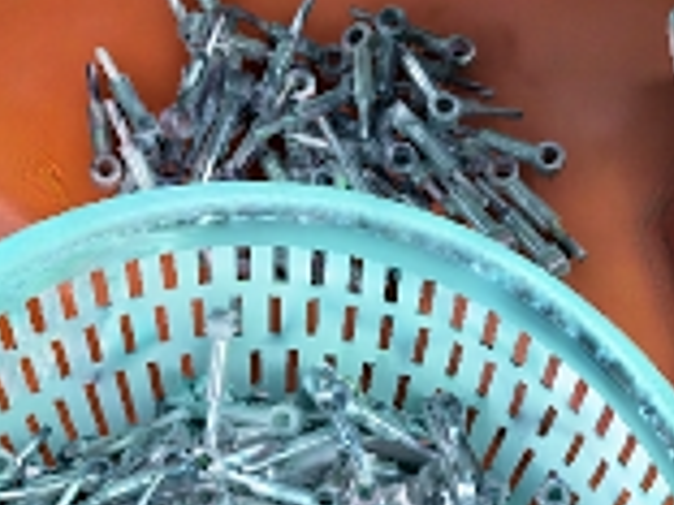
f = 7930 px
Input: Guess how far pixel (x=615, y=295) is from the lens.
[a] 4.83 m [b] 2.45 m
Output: b
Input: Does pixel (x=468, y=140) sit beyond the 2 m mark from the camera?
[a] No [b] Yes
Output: b
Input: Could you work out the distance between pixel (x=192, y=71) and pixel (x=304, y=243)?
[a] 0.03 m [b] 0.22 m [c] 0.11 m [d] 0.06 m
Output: c
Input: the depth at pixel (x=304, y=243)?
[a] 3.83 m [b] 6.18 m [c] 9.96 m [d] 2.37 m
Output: d
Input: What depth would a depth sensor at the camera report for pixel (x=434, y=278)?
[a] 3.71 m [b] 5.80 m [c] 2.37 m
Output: c
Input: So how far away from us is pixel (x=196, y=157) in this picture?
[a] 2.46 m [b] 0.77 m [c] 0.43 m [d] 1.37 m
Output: a
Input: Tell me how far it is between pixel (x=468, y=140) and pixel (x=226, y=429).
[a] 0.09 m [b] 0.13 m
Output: b
